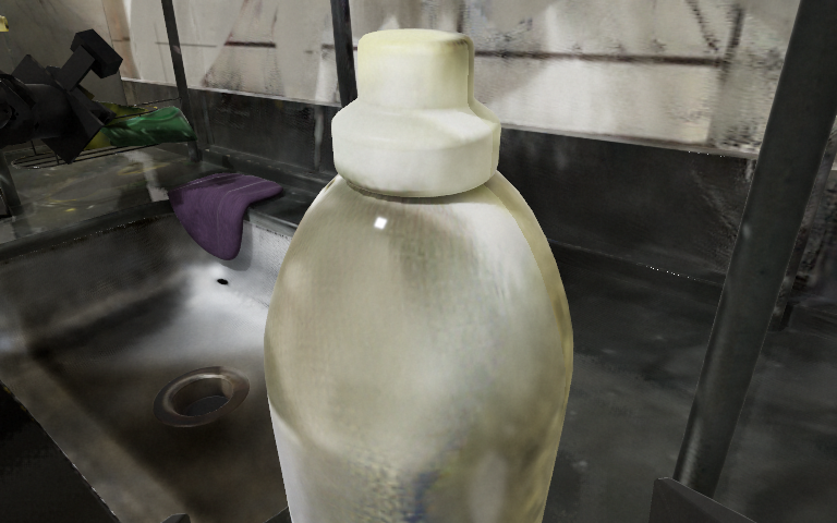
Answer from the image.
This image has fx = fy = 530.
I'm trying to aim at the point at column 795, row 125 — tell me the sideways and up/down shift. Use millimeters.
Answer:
right: 106 and up: 70
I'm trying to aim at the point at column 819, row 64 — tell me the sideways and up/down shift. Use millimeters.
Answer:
right: 107 and up: 86
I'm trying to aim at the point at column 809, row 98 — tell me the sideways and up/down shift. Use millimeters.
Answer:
right: 107 and up: 77
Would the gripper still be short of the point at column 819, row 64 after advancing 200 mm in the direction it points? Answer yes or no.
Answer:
no
